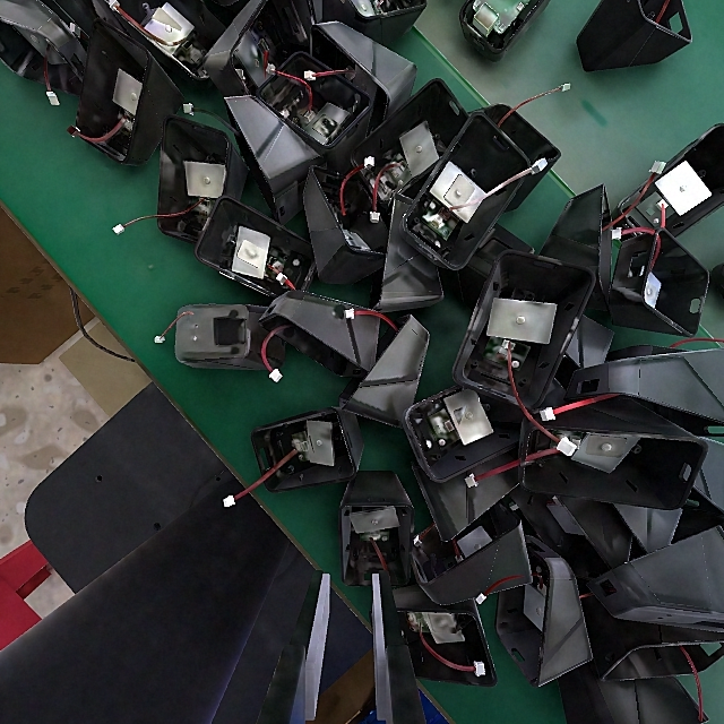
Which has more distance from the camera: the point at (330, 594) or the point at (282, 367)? point at (330, 594)
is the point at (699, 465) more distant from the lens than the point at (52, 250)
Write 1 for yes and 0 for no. 0
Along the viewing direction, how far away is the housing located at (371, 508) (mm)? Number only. 193
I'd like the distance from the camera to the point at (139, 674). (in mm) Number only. 204
